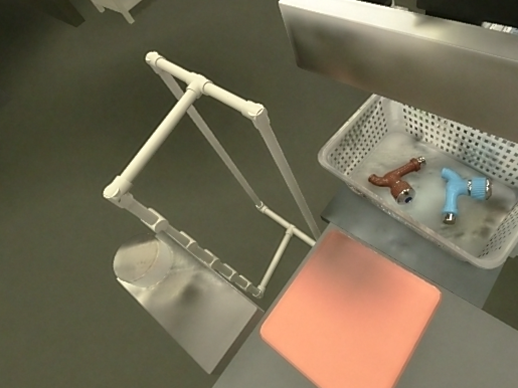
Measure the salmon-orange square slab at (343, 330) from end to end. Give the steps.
True span ≈ 17.1 cm
Opposite edges: (313, 382), (386, 258)
Span in the image = √((386 − 313)² + (382 − 258)²) = 144 px
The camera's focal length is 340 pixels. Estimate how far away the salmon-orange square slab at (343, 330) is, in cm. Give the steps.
Distance from the camera = focal length × true span ÷ span in the image = 340 × 17.1 ÷ 144 = 40.4 cm
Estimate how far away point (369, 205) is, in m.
0.646
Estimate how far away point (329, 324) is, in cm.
41.6
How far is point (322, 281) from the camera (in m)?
0.444
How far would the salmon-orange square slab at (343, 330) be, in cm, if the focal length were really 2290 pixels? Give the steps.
Distance from the camera = focal length × true span ÷ span in the image = 2290 × 17.1 ÷ 144 = 271.9 cm
